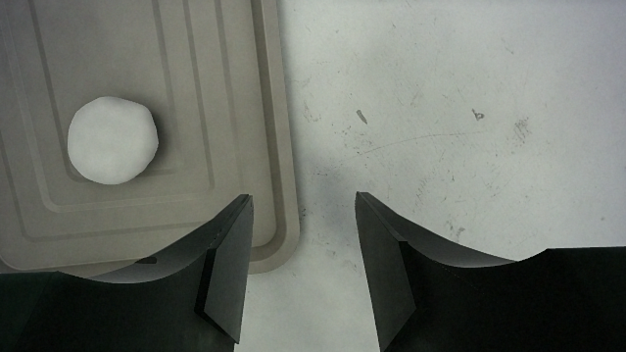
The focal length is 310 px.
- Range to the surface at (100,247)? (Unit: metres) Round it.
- 0.25 m
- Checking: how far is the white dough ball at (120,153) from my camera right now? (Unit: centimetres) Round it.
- 21 cm
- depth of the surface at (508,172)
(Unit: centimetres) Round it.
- 26 cm
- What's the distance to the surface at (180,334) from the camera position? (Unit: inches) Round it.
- 3 in
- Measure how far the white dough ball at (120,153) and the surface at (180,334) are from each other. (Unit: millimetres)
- 174 mm
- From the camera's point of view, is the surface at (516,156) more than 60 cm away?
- no
